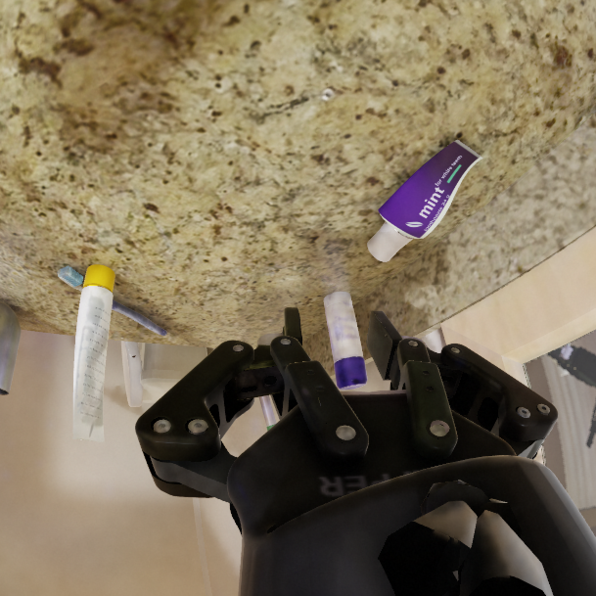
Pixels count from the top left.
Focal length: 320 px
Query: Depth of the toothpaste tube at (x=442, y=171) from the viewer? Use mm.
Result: Approx. 212mm
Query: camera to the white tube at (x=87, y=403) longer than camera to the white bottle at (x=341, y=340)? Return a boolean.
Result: False
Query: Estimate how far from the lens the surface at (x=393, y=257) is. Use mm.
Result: Approx. 333mm
